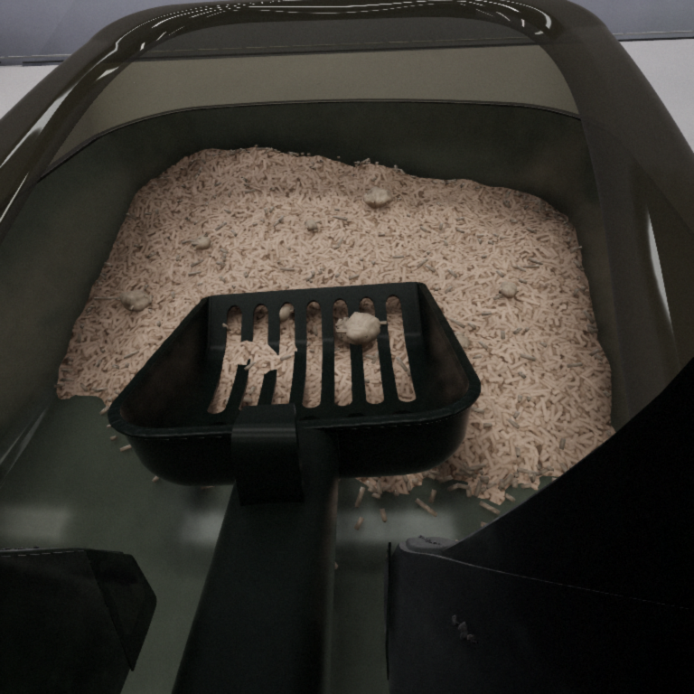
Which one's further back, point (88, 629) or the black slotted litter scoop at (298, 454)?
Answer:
the black slotted litter scoop at (298, 454)
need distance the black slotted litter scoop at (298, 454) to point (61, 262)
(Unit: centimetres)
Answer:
19.2 centimetres
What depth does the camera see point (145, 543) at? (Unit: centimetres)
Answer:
17.9 centimetres
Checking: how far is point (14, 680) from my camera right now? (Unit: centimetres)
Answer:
6.2 centimetres
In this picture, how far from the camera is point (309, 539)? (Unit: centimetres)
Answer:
10.2 centimetres
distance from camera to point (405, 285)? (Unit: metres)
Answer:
0.237 metres
